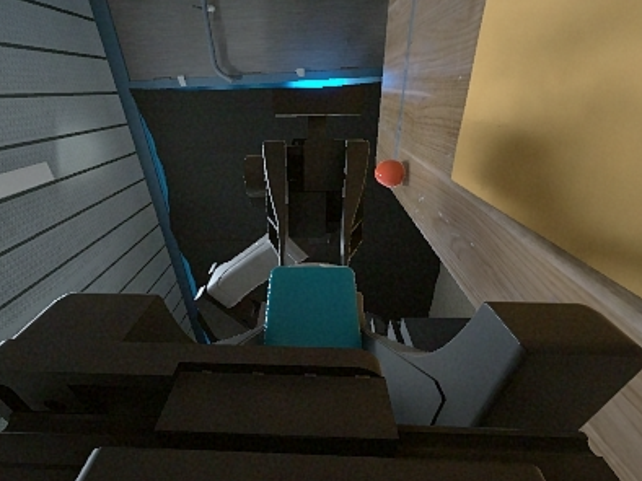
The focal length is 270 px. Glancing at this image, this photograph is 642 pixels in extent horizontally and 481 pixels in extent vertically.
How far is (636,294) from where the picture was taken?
0.168 metres

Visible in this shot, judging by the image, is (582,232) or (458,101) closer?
(582,232)

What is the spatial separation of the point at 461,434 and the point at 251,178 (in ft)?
1.111

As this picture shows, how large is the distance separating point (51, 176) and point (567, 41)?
190.9 centimetres

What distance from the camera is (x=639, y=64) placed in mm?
161

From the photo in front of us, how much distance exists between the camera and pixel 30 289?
1.200m

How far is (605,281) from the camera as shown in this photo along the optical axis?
18.9 centimetres

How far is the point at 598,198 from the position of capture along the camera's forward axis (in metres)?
0.188

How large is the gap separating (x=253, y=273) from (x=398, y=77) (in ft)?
1.732

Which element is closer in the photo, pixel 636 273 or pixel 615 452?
pixel 636 273

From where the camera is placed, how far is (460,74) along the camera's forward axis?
350 mm

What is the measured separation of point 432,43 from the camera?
427mm

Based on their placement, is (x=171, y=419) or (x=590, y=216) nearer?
(x=171, y=419)

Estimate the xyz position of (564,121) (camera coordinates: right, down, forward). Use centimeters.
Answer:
(17.3, -8.7, 20.8)

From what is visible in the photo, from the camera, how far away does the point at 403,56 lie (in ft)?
1.864

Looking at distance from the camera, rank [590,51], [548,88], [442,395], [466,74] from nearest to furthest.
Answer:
[442,395] → [590,51] → [548,88] → [466,74]

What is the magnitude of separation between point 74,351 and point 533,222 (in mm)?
295

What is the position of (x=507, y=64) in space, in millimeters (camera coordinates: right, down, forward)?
(171, -166, 264)

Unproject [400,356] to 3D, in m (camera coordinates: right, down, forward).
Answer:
(0.025, 0.038, 0.095)

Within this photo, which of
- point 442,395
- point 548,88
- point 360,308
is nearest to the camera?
point 442,395

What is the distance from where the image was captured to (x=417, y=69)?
490 millimetres

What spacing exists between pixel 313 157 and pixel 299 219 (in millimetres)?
65
